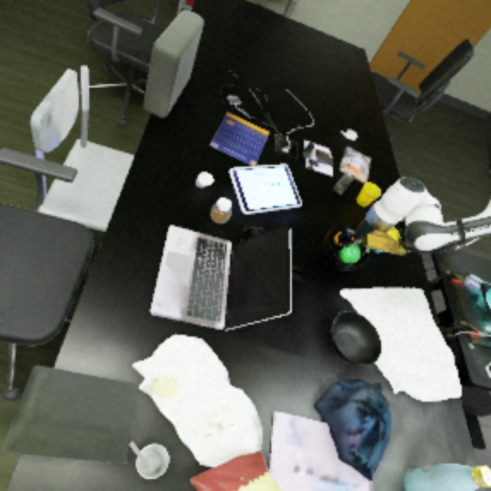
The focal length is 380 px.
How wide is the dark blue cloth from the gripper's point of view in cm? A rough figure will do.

roughly 17 cm

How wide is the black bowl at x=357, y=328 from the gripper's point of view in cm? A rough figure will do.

roughly 15 cm

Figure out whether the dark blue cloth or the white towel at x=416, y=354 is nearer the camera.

Closer: the dark blue cloth

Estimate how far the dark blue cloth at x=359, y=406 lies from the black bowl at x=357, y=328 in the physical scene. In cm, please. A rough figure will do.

roughly 29 cm

